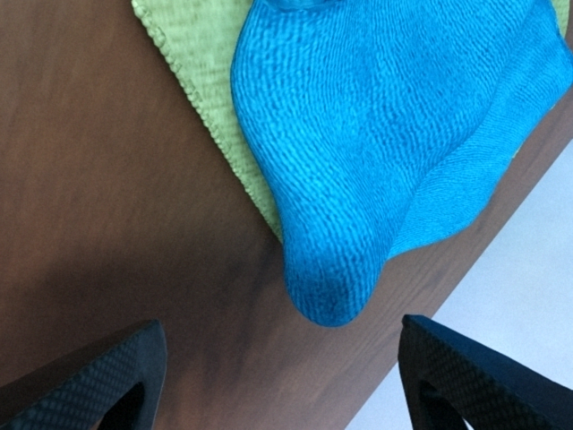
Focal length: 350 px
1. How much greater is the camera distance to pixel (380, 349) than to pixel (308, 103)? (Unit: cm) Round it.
29 centimetres
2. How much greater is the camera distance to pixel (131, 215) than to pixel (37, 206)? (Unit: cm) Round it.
2 centimetres
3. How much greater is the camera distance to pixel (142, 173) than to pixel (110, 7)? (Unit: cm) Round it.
3 centimetres
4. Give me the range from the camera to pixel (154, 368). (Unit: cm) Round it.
8 centimetres
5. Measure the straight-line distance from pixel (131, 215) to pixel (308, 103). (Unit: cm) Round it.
8 centimetres
